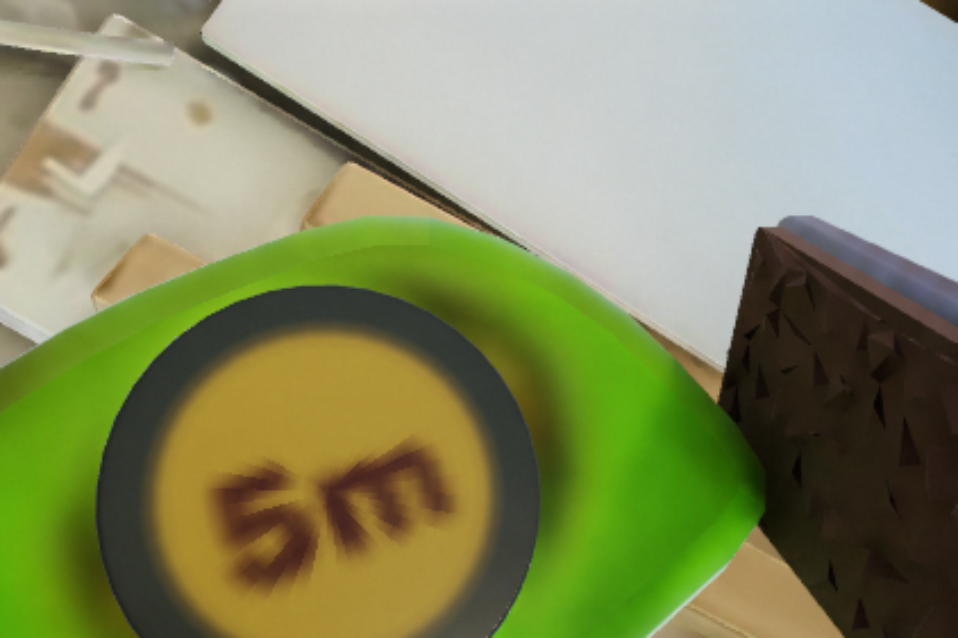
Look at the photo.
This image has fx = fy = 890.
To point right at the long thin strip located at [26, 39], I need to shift 0.069m left and 0.019m up.
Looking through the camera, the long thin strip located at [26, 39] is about 0.211m away.
